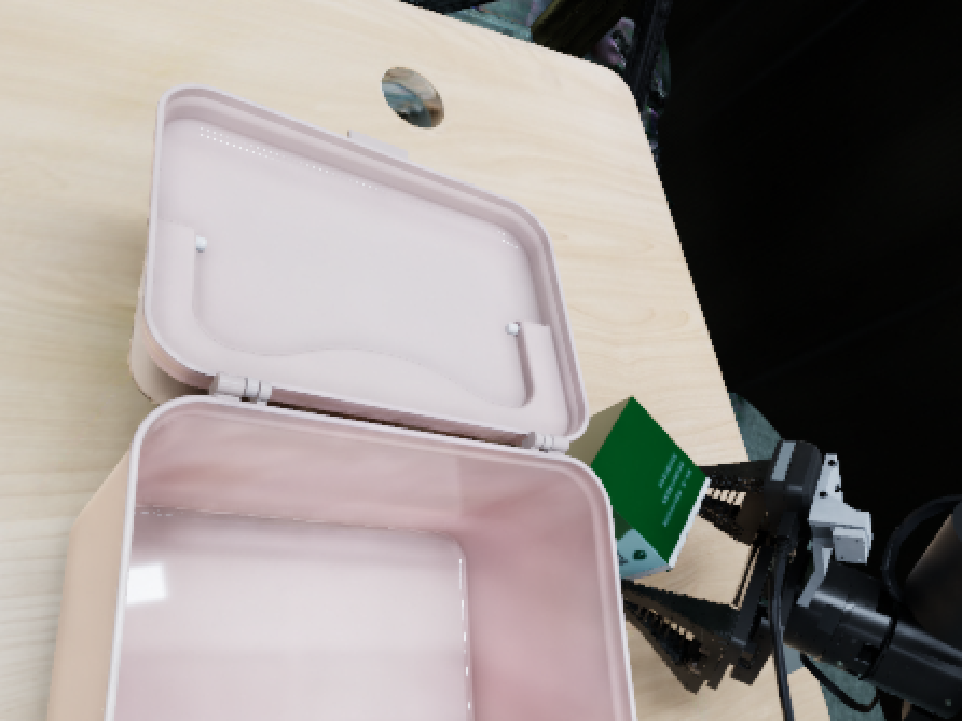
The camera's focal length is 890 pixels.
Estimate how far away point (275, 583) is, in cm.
43.8
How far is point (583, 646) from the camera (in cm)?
42.0
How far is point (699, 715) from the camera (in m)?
0.585
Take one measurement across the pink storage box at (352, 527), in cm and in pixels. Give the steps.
Real span ≈ 22.5 cm
Edges: (108, 477), (621, 582)
Apparent span = √((621 − 108)² + (582 − 477)²) = 524 px
